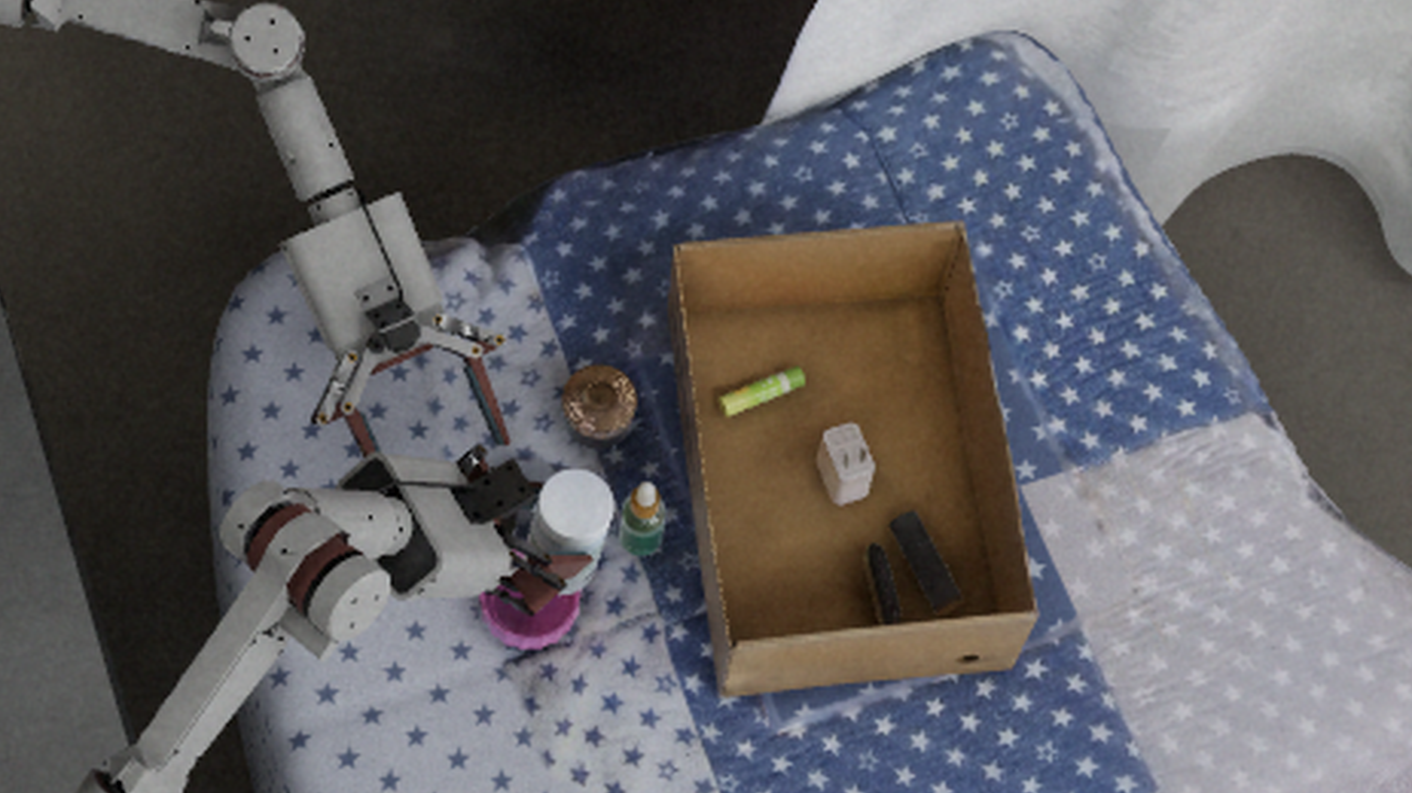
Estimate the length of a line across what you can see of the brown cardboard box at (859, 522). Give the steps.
Physical size ≈ 31.2 cm
Endpoints: (821, 232), (881, 679)
Size in pixels = √((881 - 821)² + (679 - 232)²) = 451 px
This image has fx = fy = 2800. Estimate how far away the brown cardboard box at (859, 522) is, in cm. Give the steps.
Depth = focal length × physical size / size in pixels = 2800 × 31.2 / 451 = 193.7 cm
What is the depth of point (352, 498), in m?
1.611
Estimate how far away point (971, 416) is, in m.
1.976
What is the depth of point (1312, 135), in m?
2.564
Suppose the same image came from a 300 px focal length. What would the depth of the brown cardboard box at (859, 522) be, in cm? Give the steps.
Depth = focal length × physical size / size in pixels = 300 × 31.2 / 451 = 20.8 cm
